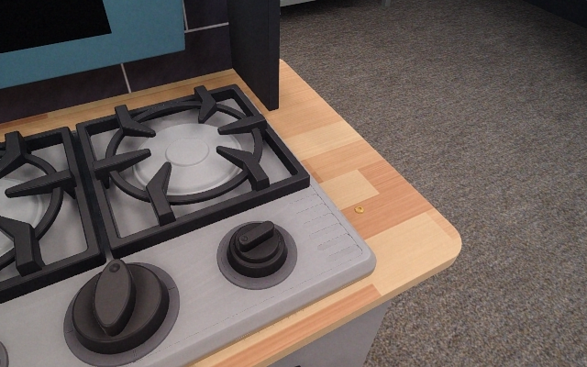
### I want to know how far the knob at column 127, row 311 is from the camera. [millimetres] Reply in plain English.
The knob at column 127, row 311 is at a depth of 199 millimetres.

### Which has the larger distance to the camera, the surface at column 180, row 101 or the surface at column 357, row 307? Reply in plain English.
Of the surface at column 180, row 101 and the surface at column 357, row 307, the more remote from the camera is the surface at column 180, row 101.

### How far does the surface at column 436, row 299 lie from the point of view of this shot? [millimetres] Reply in plain English.
The surface at column 436, row 299 has a depth from the camera of 836 millimetres.

### Estimate depth: the surface at column 52, row 175. [millimetres] Reply in plain English.
Seen from the camera, the surface at column 52, row 175 lies at a depth of 260 millimetres.

